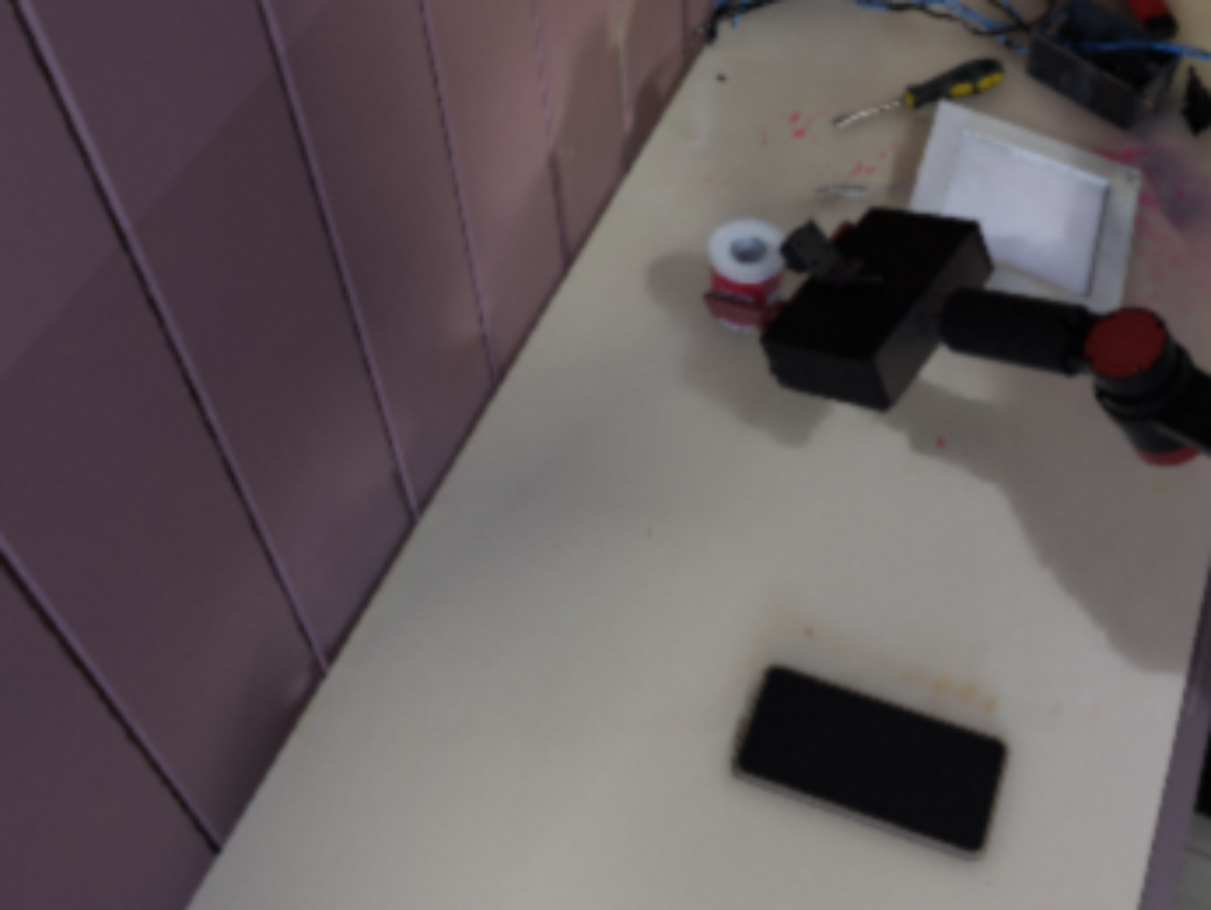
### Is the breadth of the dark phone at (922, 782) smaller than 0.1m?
yes

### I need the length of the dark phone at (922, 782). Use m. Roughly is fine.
0.15

